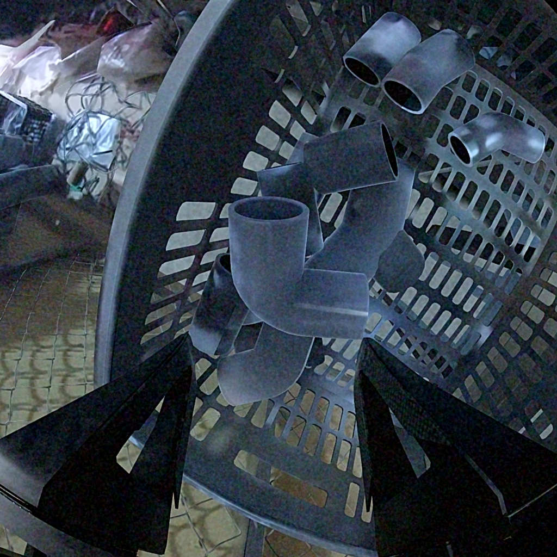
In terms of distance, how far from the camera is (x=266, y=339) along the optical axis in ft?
0.702

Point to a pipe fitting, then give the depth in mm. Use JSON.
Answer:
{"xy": [266, 365], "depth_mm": 206}

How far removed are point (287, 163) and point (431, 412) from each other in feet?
0.684

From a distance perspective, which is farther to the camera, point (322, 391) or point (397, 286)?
point (322, 391)

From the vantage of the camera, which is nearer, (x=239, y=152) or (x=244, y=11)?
(x=244, y=11)

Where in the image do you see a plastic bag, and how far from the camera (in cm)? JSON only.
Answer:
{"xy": [123, 67], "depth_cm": 63.1}

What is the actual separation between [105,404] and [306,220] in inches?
5.08

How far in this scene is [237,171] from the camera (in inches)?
6.48

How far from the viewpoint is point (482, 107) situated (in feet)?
0.575

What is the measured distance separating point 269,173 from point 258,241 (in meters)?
0.057

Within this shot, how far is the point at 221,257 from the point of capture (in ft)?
0.701

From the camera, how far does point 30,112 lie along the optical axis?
59.5 centimetres

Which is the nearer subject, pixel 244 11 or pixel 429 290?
pixel 244 11

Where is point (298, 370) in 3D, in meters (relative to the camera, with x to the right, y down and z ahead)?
(0.016, 0.073, 0.212)

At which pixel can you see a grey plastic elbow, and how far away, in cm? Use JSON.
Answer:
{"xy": [261, 280], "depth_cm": 15.5}

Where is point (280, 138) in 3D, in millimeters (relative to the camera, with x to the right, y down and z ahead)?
(2, -104, 188)

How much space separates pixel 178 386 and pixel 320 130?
0.237 metres

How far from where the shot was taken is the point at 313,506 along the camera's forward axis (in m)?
0.166

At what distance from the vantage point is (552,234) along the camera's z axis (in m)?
0.177

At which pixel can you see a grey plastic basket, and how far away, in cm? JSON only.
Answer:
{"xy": [199, 80], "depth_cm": 9.2}

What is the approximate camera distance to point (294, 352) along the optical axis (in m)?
0.208
